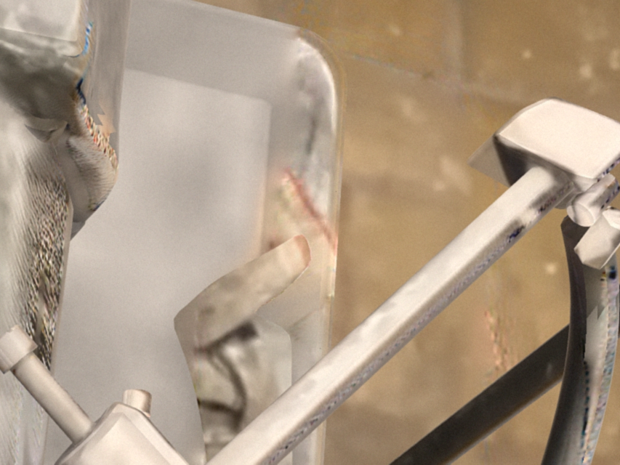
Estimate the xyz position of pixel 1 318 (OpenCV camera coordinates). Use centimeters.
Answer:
(-11.0, 3.1, 85.3)

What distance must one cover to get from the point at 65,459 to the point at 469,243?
0.469ft

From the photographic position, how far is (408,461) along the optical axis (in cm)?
125.5

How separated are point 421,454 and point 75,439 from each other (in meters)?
0.63

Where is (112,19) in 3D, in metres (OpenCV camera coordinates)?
(-0.076, -0.082, 0.922)

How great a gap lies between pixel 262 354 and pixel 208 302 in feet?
0.14

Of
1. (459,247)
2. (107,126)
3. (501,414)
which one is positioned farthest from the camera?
(501,414)

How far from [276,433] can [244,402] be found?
2.124ft

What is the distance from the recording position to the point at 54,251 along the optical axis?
0.91 m

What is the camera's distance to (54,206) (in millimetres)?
911

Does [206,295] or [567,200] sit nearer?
[567,200]

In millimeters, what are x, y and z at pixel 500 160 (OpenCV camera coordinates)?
(58, -22, 726)

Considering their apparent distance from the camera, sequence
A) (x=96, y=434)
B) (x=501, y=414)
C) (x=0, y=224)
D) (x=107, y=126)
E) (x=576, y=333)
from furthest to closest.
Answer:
(x=501, y=414), (x=107, y=126), (x=0, y=224), (x=576, y=333), (x=96, y=434)

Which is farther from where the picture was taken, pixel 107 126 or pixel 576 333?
pixel 107 126

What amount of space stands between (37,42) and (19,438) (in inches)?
5.65

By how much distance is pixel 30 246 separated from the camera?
881mm

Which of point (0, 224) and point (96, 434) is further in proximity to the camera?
point (0, 224)

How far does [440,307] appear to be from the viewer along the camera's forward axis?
2.263 feet

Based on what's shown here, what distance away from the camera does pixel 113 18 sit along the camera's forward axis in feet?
3.03

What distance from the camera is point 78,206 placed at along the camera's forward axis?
3.200 ft

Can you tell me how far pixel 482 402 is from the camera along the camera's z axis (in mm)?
1194

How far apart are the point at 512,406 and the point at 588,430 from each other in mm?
393

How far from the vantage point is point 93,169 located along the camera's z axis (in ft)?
3.10
